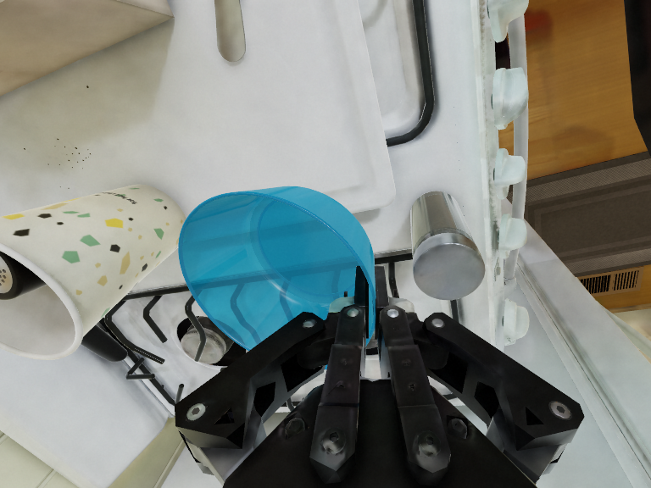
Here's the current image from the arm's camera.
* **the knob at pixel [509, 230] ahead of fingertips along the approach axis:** 0.142 m
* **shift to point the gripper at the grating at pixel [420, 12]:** 0.034 m right / 0.142 m up
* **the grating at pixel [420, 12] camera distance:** 0.197 m
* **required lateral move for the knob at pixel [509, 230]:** right
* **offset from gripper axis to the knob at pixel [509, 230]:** 0.153 m right / 0.040 m down
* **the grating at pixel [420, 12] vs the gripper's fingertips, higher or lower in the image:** higher
